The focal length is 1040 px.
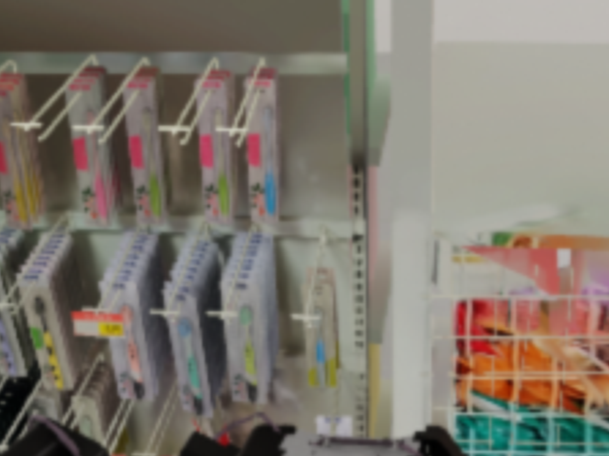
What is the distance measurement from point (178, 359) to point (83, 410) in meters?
0.279

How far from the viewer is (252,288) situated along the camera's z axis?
1.522 meters

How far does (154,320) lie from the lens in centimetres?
167.2

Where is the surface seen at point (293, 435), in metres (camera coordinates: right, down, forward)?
(-0.014, 0.264, 1.316)

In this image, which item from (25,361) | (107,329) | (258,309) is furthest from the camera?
(25,361)

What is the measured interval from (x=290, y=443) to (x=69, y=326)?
53.7 centimetres

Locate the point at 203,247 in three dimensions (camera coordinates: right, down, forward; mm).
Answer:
(-156, 30, 1621)

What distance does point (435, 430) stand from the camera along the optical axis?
126.4 cm

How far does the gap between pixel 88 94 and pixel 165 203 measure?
212 mm

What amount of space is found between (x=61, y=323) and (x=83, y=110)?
347 millimetres

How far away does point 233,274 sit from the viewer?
5.072 ft

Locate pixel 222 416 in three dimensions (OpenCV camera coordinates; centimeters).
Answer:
(-14.6, 33.6, 185.0)

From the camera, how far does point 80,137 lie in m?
1.525

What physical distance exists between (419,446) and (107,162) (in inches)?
25.49

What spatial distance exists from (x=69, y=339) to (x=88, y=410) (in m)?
0.151

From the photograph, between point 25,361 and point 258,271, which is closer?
point 258,271

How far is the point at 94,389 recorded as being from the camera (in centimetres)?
178.2

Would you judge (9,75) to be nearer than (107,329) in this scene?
No

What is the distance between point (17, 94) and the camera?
1.524 metres

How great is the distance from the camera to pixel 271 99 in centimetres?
148.1

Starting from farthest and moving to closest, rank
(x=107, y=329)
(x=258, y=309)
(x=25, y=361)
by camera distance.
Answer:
1. (x=25, y=361)
2. (x=258, y=309)
3. (x=107, y=329)

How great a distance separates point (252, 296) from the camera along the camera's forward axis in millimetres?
1530

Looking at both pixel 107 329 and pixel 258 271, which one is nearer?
pixel 107 329
